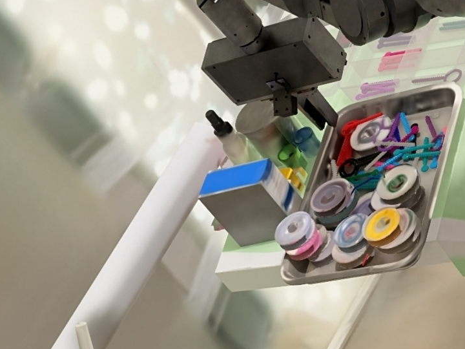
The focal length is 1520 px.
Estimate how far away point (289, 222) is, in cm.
194.9
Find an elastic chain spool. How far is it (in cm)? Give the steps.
Location: (394, 188)
Opposite edges: (377, 194), (419, 173)
Apparent size = sqrt((419 - 377)^2 + (194 - 173)^2) = 47 px
Actual size: about 5.8 cm
Depth = focal length * actual size / apparent size = 1520 * 5.8 / 47 = 187.6 cm
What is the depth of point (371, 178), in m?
1.935
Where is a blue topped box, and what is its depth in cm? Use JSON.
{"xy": [238, 196], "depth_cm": 196.9}
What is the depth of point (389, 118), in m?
2.046
